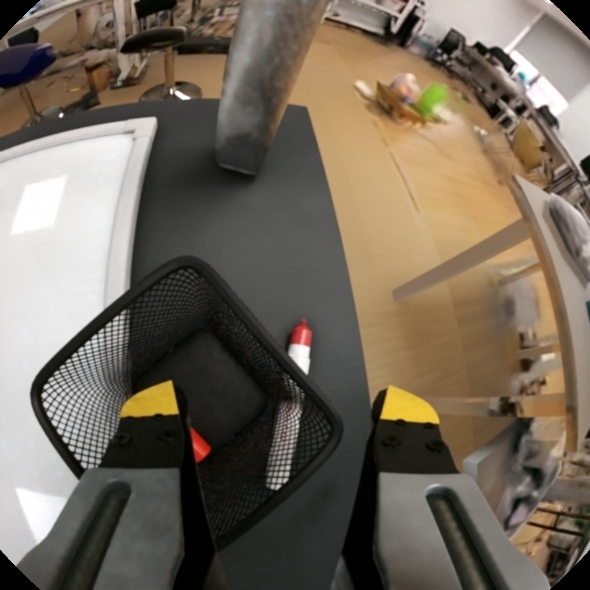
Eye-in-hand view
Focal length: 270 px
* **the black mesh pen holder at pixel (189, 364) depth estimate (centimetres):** 16.5
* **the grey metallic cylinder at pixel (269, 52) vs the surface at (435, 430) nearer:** surface at (435, 430)
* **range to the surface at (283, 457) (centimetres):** 15.1
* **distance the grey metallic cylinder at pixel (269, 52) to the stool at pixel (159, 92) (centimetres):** 159.1
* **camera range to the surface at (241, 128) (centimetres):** 16.7
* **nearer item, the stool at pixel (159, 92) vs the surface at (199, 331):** surface at (199, 331)
